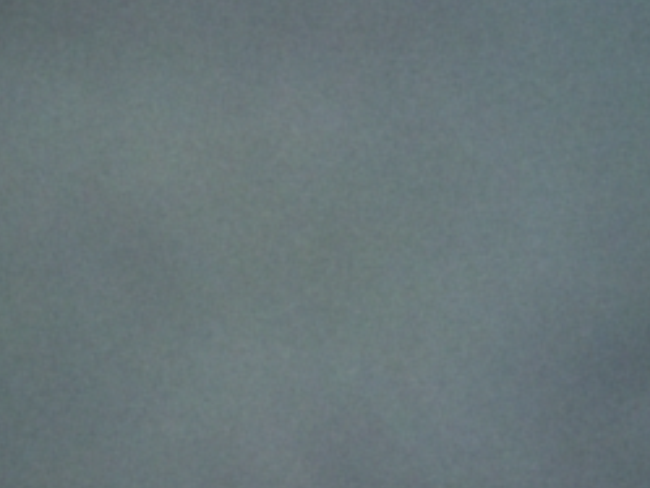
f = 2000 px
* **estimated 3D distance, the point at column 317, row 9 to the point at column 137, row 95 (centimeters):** 41
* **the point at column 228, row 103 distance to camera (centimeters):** 316
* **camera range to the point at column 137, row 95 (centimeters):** 327
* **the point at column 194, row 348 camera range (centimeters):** 336
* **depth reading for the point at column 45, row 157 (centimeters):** 343
